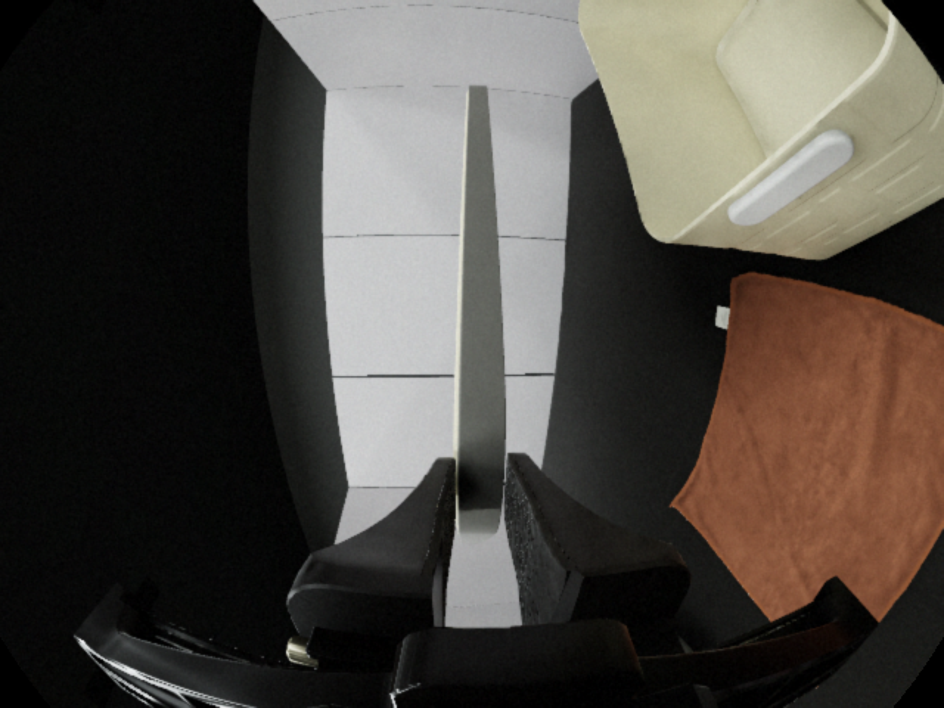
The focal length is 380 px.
true width of the box lid @ [487, 438]	0.6 in
the box lid @ [487, 438] distance from viewpoint	4.5 in
